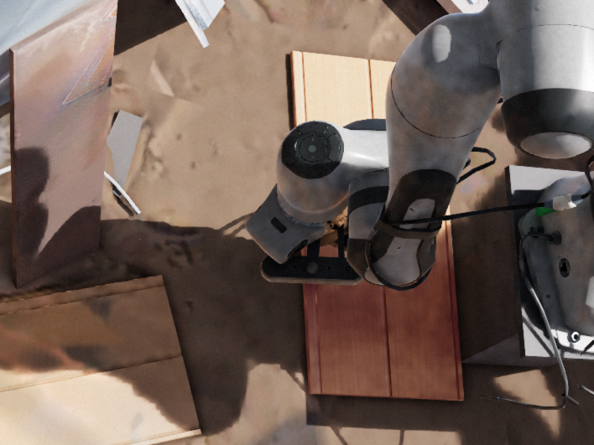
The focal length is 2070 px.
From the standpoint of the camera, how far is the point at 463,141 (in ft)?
6.96

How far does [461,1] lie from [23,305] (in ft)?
2.43

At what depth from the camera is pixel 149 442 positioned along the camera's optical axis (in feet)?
8.10

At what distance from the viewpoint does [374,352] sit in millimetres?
2632

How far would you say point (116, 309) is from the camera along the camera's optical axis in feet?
8.20

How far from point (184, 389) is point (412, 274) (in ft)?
1.18

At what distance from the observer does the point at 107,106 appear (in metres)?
2.36

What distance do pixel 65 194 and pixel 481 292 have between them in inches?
22.36

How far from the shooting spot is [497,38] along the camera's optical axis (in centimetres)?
200.8

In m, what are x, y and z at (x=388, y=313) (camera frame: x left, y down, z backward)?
(-0.116, 0.117, -2.656)

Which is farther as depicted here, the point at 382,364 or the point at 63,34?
the point at 382,364

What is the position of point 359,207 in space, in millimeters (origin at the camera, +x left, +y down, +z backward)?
(-70, -17, -2317)

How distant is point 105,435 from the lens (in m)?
2.45

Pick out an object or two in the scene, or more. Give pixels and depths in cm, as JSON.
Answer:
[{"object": "grey offcut", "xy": [124, 130], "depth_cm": 256.6}, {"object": "brown board", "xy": [73, 90], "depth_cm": 230.1}, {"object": "light tan plank", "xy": [5, 396], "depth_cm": 241.2}]

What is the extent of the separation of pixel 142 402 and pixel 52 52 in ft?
1.55

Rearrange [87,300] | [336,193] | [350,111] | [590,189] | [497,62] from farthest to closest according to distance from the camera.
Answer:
[350,111], [87,300], [336,193], [590,189], [497,62]

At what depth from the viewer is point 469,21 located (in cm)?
203.0

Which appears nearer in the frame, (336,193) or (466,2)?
(336,193)
